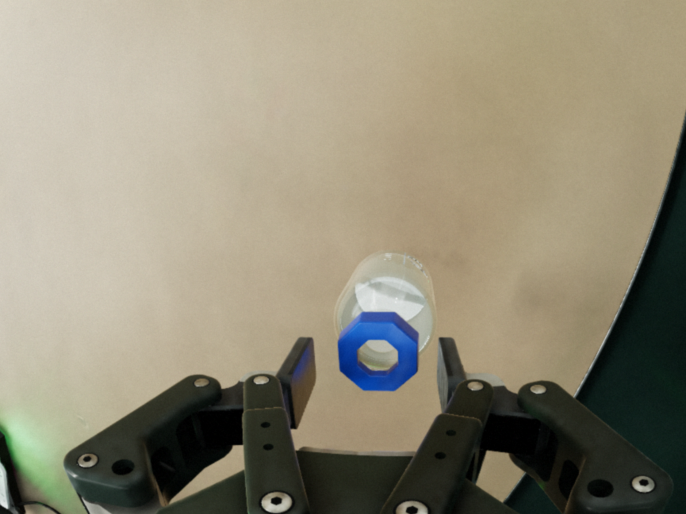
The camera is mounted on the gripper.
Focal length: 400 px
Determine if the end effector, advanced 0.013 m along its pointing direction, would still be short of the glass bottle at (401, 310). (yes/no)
yes

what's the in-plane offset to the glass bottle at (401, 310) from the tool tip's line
Just 0.011 m right and 0.011 m up.

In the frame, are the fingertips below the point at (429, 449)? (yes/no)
No.

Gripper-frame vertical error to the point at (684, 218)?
The point at (684, 218) is 0.043 m up.

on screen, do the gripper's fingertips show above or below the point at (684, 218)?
In the image, the gripper's fingertips are below the point at (684, 218).

